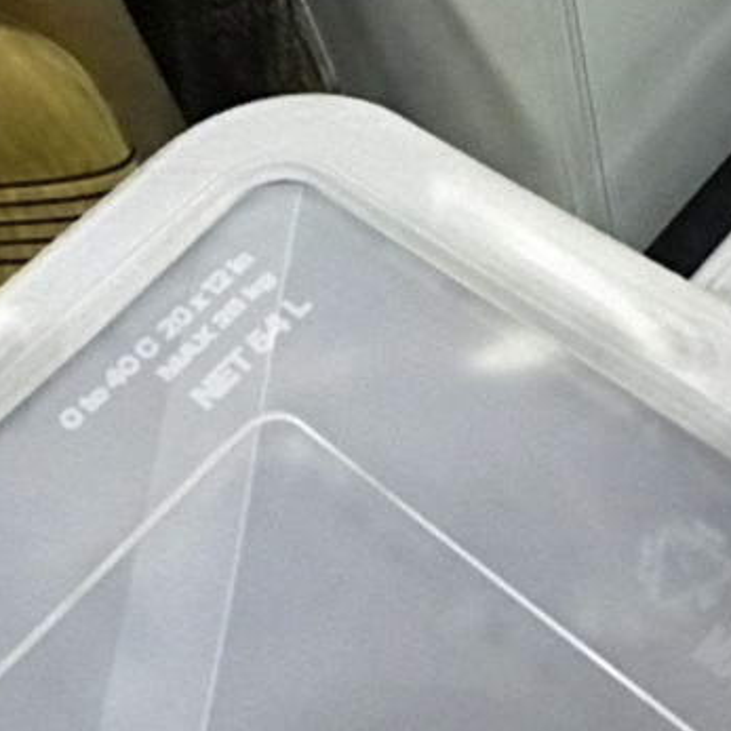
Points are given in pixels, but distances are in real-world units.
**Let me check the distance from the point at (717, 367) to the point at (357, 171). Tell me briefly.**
Close to 11.7 cm.

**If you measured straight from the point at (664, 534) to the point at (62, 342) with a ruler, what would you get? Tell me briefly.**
Somewhere around 16.8 cm.

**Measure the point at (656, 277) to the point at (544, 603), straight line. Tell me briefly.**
They're about 8.5 cm apart.

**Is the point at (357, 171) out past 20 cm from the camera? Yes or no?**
yes

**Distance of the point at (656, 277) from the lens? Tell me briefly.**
About 32.4 cm from the camera.

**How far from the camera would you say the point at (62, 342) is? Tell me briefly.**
Approximately 36.5 cm.

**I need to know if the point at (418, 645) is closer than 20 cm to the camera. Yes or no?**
no

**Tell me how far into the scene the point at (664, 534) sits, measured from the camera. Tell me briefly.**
Its depth is about 29.8 cm.

